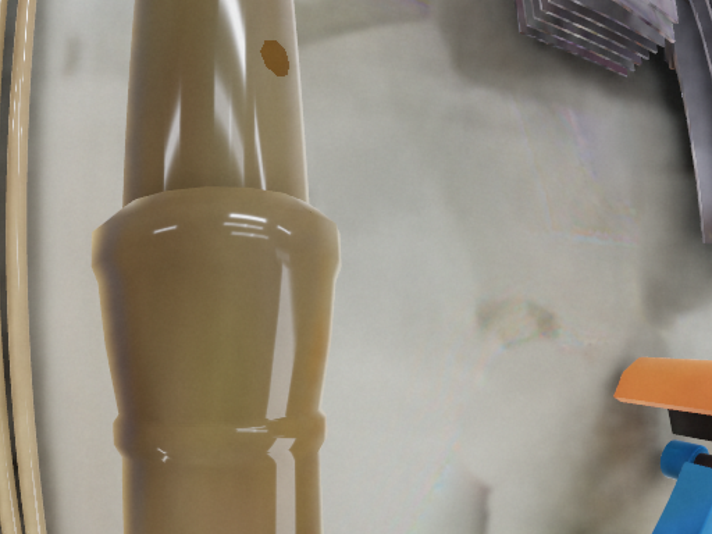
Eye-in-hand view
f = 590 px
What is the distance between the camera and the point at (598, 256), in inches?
7.7 inches
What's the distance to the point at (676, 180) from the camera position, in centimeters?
21.4 centimeters
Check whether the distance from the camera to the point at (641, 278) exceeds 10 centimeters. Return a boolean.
True
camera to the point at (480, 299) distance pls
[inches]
7.1 inches
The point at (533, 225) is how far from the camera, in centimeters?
19.0 centimeters
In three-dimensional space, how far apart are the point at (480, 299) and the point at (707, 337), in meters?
0.108 meters
